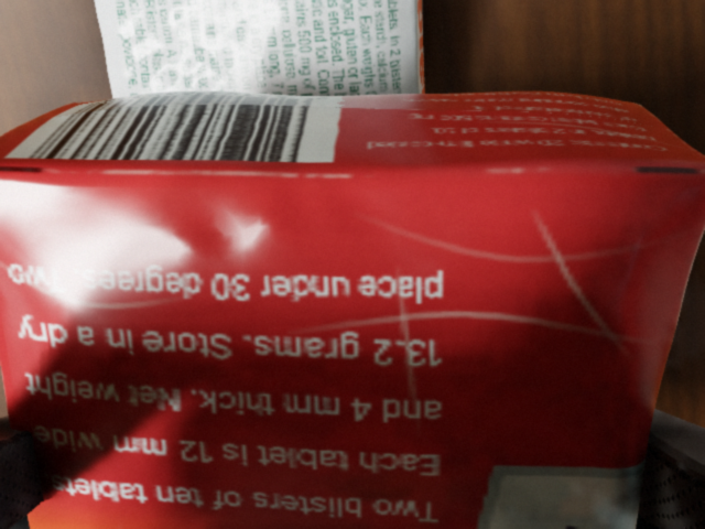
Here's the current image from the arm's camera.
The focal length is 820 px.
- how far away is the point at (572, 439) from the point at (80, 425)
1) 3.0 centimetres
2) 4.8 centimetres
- 2)
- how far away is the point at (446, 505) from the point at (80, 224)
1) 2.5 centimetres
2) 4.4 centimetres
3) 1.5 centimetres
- 2)
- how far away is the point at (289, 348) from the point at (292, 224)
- 1.2 centimetres
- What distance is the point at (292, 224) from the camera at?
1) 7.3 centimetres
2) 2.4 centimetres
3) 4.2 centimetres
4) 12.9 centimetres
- 1)
